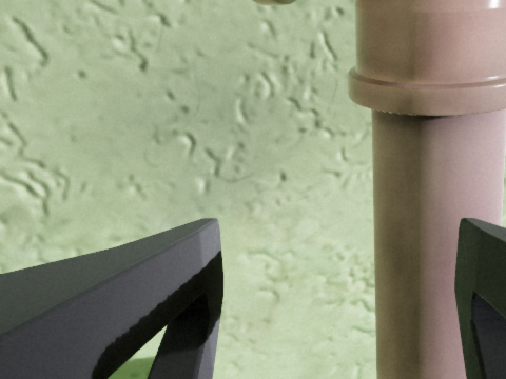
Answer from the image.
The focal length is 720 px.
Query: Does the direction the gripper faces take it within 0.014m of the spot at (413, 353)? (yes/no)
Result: no
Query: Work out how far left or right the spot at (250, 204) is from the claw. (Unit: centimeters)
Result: left 4.4
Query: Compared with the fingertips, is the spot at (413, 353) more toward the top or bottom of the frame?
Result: bottom
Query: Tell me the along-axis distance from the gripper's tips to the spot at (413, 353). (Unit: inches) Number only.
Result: 0.4
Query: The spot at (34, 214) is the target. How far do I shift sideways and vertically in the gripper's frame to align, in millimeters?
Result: left 135; down 84
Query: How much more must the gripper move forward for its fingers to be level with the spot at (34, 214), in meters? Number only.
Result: 0.176
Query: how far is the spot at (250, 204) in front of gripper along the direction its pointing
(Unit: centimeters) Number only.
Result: 21.4
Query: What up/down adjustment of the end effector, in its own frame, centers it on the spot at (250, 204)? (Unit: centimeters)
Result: down 9.9
